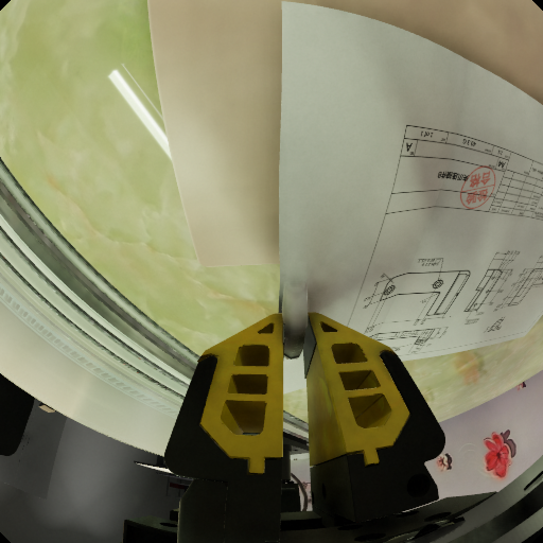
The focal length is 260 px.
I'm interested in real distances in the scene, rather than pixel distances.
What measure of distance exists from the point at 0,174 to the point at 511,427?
893 millimetres

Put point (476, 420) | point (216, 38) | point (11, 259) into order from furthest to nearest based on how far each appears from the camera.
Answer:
point (476, 420) > point (11, 259) > point (216, 38)

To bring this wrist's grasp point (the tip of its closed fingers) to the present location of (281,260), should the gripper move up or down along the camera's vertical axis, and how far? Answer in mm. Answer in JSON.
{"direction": "up", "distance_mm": 23}

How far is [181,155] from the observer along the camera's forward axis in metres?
0.090

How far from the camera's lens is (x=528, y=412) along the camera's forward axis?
0.327 m

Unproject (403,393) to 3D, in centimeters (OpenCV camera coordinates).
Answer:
(3.5, 3.3, 5.8)

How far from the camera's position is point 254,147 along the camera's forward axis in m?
0.089

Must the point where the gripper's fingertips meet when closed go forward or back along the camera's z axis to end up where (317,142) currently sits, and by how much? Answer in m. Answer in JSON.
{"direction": "back", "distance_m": 0.045}

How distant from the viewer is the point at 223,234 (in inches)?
4.52

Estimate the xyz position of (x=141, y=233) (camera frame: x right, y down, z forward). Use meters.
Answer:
(-0.064, -0.018, 0.115)

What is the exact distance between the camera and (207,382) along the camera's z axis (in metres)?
0.064

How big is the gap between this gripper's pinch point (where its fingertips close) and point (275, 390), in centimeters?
4.6

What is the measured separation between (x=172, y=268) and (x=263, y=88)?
0.097 m

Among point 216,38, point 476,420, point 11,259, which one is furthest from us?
point 476,420

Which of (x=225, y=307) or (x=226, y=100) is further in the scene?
(x=225, y=307)

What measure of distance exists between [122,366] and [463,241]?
0.289m

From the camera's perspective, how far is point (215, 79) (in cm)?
7.1

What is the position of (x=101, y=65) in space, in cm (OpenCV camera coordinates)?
(-6.6, -8.0, 6.2)

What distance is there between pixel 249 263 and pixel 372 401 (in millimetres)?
84

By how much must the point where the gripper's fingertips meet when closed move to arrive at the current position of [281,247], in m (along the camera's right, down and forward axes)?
(-0.006, -0.027, -0.024)

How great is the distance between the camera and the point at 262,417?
2.80 inches

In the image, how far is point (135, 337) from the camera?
0.185m

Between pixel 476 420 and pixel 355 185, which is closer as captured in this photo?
pixel 355 185

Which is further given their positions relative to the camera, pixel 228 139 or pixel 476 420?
pixel 476 420

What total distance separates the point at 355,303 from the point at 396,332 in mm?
66

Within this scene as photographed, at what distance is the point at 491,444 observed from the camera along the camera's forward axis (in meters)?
0.344

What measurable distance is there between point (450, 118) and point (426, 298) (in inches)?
4.29
